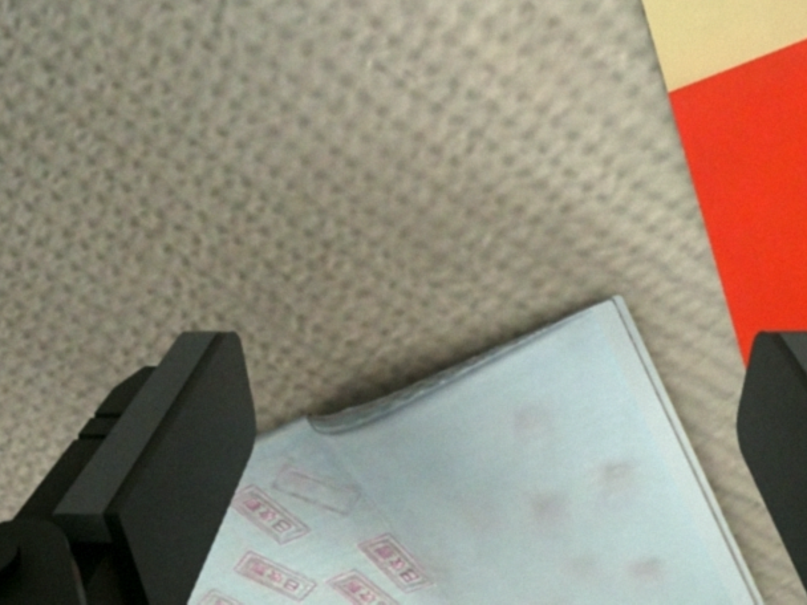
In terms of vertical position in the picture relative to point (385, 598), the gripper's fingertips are further up.
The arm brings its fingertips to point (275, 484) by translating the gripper 3.9 in left, 6.8 in down and 6.0 in forward.
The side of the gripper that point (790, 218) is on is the right.
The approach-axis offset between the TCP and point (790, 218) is 6.0 in.
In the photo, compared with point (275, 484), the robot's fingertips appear higher.
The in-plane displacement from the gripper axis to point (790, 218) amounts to 4.4 in right and 1.5 in down.
